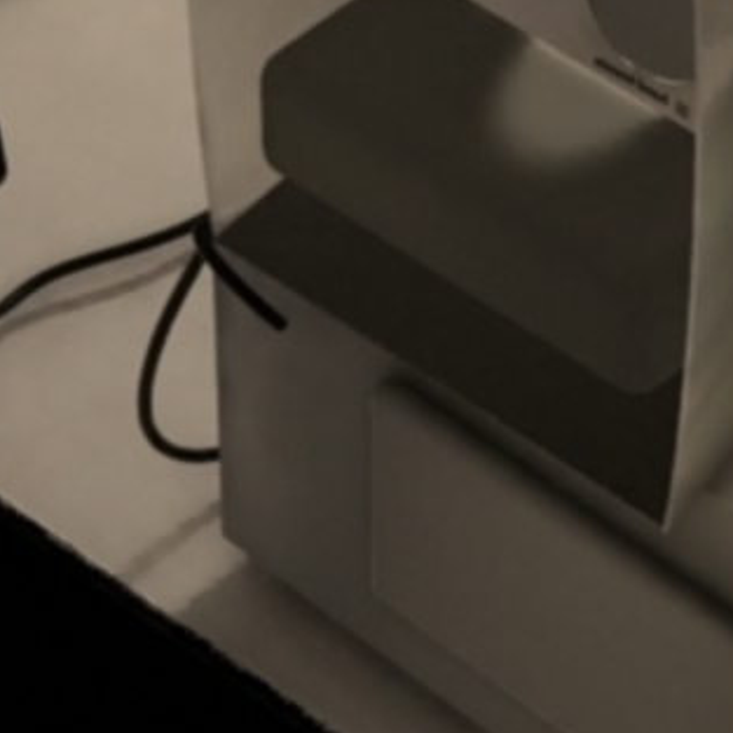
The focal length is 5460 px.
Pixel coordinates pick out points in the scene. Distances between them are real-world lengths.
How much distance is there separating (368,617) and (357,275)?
0.724 ft

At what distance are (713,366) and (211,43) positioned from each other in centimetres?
26.3

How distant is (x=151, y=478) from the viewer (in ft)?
8.314

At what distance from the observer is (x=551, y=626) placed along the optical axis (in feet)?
7.490

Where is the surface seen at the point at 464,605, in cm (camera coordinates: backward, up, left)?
(-232.6, -10.2, -4.2)

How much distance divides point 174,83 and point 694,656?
0.623 m

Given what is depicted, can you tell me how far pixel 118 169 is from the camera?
2.686 m

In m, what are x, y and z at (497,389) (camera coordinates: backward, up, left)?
(-2.208, -0.009, -0.053)

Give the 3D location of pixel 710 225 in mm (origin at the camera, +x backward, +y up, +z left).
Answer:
(-2041, 53, -129)

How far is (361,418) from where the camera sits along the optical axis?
2.334m

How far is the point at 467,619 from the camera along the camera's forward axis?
233.1cm

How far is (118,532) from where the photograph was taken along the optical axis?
8.233 ft

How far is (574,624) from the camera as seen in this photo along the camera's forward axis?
2.268 metres

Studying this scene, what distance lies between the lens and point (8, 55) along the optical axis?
2.747m

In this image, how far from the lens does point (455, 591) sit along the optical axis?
232.6 centimetres
